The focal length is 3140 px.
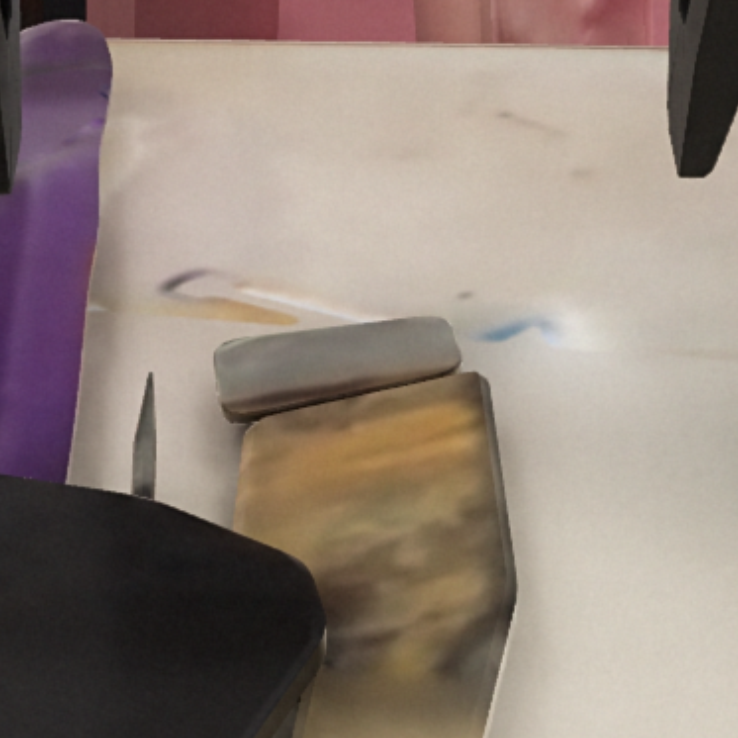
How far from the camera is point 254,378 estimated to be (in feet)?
1.14

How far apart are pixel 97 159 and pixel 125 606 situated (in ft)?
0.35

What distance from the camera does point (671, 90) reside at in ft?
1.08

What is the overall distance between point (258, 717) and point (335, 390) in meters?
0.07

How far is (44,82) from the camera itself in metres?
0.41

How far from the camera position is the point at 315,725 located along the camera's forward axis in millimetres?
293

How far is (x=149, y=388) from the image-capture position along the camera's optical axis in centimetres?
32.9

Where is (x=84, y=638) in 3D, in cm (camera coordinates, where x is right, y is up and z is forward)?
(-2.6, -2.5, 29.1)

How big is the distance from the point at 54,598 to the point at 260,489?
0.04m

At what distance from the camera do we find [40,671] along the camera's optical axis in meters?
0.29

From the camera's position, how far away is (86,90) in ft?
1.33

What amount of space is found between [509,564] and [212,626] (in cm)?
3.8

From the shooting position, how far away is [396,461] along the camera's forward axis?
0.33m

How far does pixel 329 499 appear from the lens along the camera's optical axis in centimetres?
32.6

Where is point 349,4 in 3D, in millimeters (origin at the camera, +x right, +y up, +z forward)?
(-9, 173, 1501)

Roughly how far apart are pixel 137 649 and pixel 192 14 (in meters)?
1.17

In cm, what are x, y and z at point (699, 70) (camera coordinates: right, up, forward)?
(3.2, 2.9, 30.8)

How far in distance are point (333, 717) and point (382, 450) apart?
0.05m
